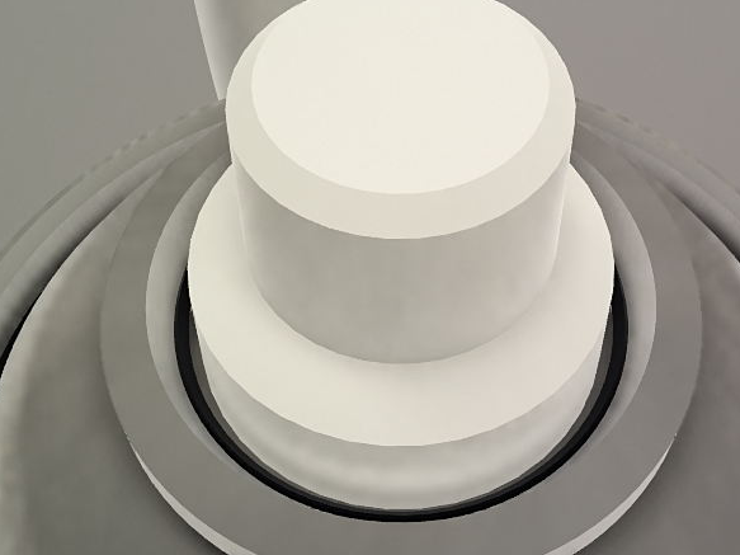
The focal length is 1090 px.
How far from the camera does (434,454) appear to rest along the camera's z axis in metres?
0.05

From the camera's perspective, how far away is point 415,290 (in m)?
0.04

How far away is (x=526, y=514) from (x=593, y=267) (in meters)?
0.01

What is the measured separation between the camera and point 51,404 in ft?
0.20

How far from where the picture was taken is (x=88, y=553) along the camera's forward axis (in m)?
0.06

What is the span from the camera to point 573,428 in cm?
5.5

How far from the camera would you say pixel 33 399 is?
0.06m

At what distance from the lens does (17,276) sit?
0.08 meters

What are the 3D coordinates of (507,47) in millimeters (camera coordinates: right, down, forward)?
(6, -9, 45)

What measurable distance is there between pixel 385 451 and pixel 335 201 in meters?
0.01

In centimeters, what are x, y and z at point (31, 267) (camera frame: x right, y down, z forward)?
(-2.4, -0.1, 7.8)

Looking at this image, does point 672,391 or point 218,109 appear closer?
point 672,391

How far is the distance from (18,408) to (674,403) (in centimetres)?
3.7

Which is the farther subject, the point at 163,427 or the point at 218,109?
the point at 218,109

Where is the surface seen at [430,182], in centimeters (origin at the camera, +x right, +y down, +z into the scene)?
(0.2, -0.4, 4.1)

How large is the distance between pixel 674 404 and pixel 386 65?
22 mm

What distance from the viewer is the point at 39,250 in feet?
0.26

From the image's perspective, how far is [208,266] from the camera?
0.05m

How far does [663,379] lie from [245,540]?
0.02 meters
